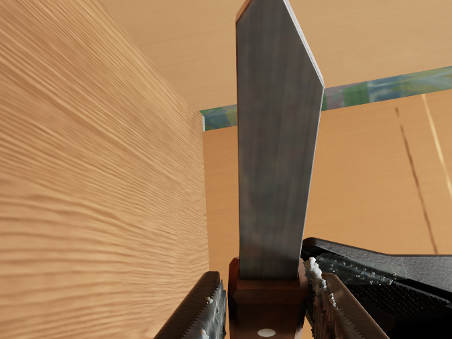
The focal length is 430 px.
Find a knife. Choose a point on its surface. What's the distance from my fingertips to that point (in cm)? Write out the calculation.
Where the fingertips would meet: at (265, 294), depth ≈ 9.6 cm
Knife: at (269, 278), depth ≈ 8.8 cm
Ahead = object depth - fingertip depth = 8.8 - 9.6 = -0.8 cm
Right of the fingertips ≈ 0.1 cm
Down from the fingertips ≈ -0.6 cm
Straight-line distance = √(ahead² + right² + down²) = √((-0.8)² + 0.1² + (-0.6)²) = 1.0 cm
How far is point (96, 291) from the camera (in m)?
0.411
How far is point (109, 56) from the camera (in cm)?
52.0
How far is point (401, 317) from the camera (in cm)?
15.2
